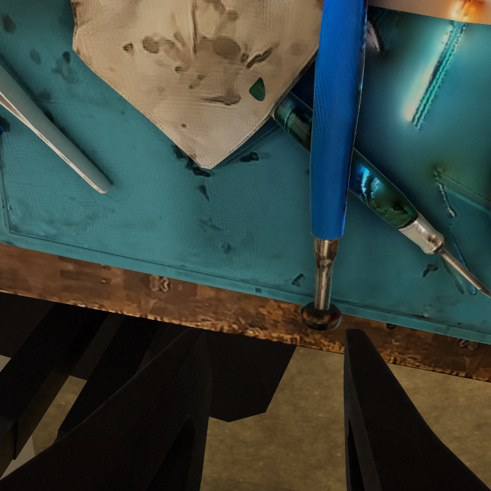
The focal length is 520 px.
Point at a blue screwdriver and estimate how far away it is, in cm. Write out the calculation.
Pixel: (342, 63)
Edge pixels: (311, 140), (354, 143)
Span in the image = sqrt((354 - 311)**2 + (143 - 140)**2) = 43 px
True span ~ 1.2 cm
Distance from the camera = focal length * true span / span in the image = 520 * 1.2 / 43 = 14.5 cm
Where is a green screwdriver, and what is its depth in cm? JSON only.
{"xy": [410, 221], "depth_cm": 16.4}
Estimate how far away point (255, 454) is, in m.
1.544
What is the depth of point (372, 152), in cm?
16.2
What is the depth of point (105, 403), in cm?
6.5
